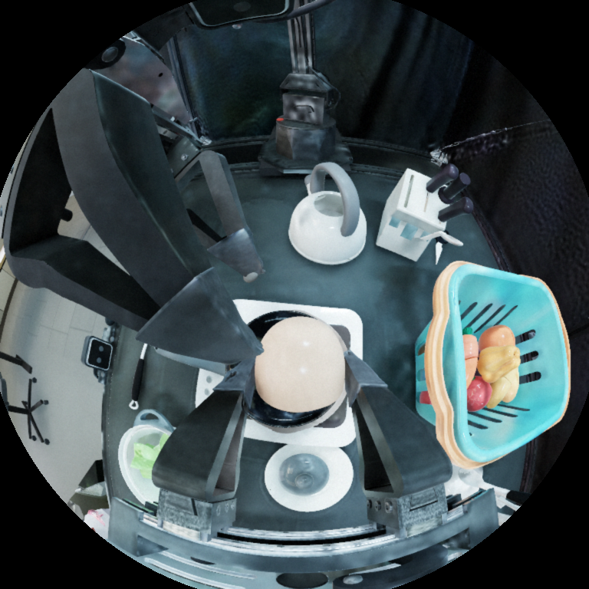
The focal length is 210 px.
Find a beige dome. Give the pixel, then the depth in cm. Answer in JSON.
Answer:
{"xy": [300, 353], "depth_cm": 8.4}

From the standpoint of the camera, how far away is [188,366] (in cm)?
24.3

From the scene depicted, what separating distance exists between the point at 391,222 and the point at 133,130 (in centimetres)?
31.8

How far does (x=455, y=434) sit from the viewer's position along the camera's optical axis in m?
0.101

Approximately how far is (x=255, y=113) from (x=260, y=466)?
0.740m

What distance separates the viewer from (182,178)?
3.74 inches

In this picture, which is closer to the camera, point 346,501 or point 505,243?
point 346,501

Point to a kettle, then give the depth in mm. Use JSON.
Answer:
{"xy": [317, 222], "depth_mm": 265}

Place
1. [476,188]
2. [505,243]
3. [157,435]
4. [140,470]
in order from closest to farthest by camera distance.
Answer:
1. [140,470]
2. [157,435]
3. [505,243]
4. [476,188]

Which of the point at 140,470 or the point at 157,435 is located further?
the point at 157,435

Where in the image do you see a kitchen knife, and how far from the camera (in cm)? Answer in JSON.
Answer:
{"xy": [435, 183], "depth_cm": 18.8}

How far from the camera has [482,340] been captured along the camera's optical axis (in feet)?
0.721

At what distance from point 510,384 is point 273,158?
0.569 meters

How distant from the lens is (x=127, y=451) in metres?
0.148

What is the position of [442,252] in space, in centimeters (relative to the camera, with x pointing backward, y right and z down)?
(-31.9, 27.0, -7.6)

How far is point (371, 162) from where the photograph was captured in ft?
1.461

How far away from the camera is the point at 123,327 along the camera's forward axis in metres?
0.263

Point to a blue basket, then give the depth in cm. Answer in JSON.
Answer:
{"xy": [466, 278], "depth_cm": 15.7}

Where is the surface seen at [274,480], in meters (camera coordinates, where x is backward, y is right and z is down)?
(-0.177, -0.023, 0.210)

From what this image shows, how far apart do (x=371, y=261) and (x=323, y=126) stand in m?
0.274

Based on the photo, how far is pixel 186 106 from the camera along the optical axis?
356 mm
